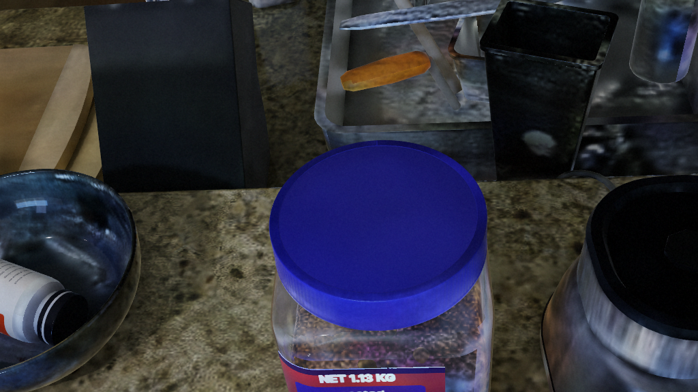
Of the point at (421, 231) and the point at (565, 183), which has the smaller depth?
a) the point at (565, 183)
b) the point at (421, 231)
b) the point at (421, 231)
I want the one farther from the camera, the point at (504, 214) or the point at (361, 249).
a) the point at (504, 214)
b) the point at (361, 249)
a) the point at (504, 214)
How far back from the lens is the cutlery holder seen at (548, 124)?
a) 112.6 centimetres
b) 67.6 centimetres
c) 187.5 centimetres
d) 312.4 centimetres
b) 67.6 centimetres
